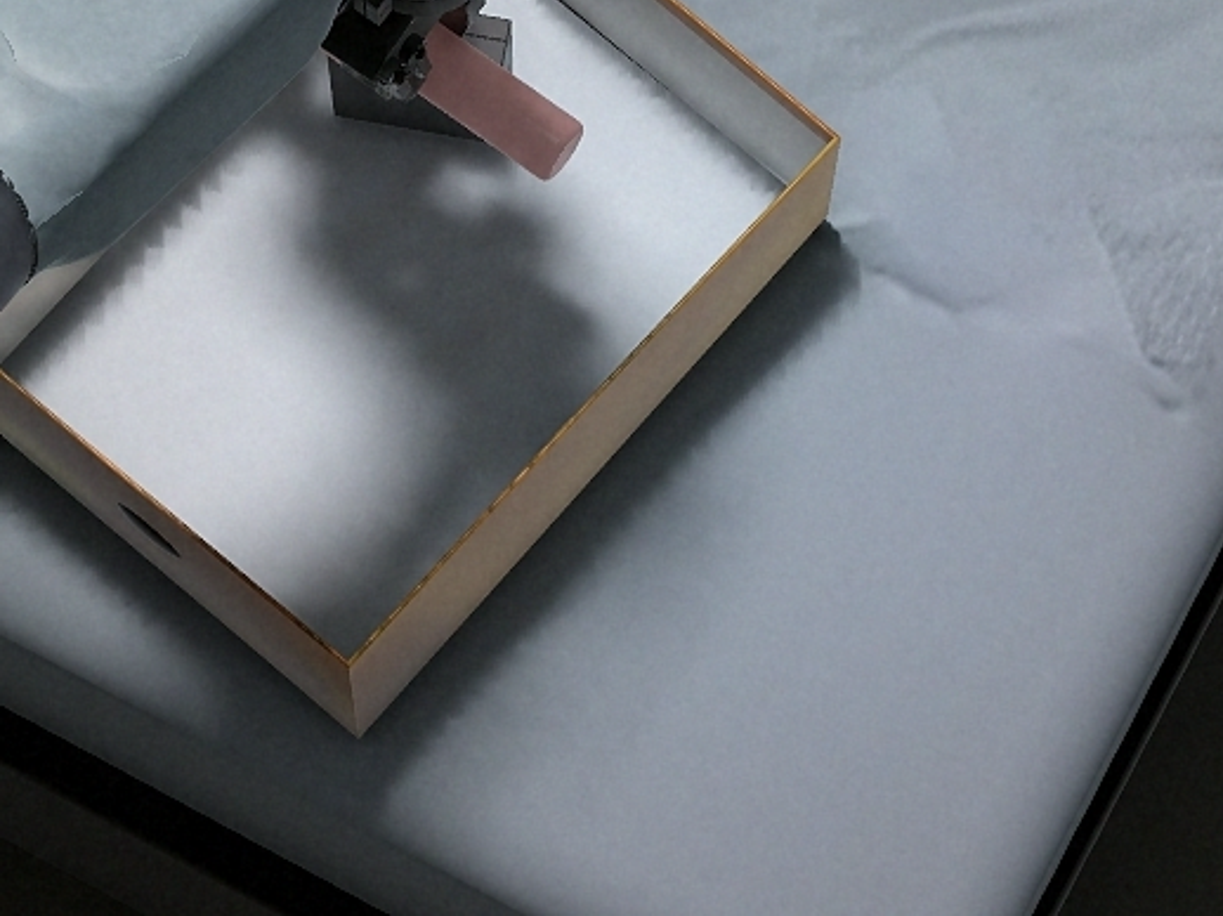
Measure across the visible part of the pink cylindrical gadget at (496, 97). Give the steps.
Actual span ~ 2.6 cm
Endpoints: (473, 131), (512, 75)
Span in pixels = sqrt((512 - 473)**2 + (131 - 75)**2) = 68 px
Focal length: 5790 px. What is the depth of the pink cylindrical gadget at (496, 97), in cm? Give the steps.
Distance from the camera = focal length * actual span / span in pixels = 5790 * 2.6 / 68 = 221.4 cm
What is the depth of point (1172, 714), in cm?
277.7
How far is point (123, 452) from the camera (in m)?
2.336
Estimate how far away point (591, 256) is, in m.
2.364
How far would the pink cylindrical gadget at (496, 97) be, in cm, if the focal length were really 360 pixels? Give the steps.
Distance from the camera = focal length * actual span / span in pixels = 360 * 2.6 / 68 = 13.8 cm
